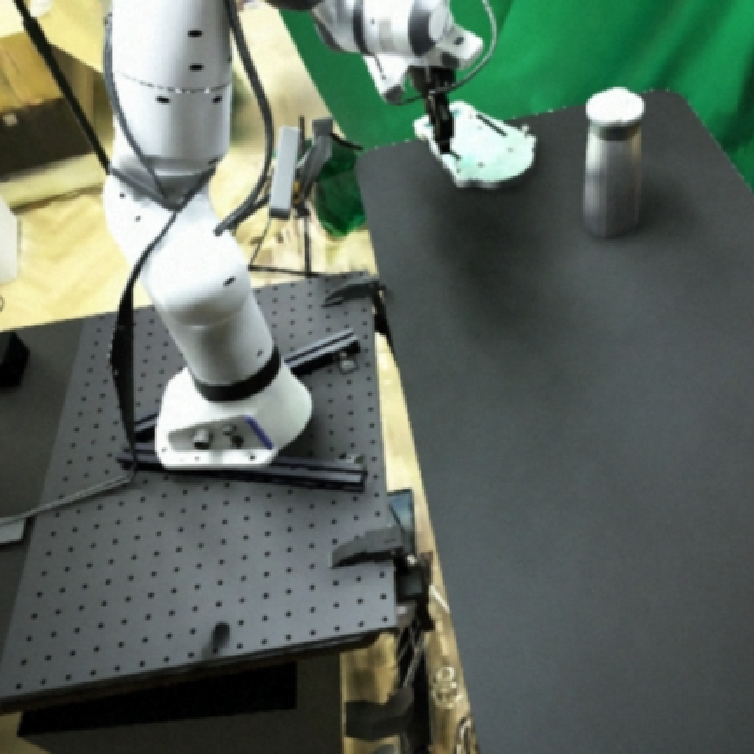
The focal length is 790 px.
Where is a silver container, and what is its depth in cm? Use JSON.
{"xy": [610, 163], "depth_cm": 126.0}
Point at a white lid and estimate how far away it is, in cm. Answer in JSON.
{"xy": [623, 107], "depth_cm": 121.2}
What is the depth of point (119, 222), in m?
0.869
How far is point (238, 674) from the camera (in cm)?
132.4
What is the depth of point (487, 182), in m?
1.480
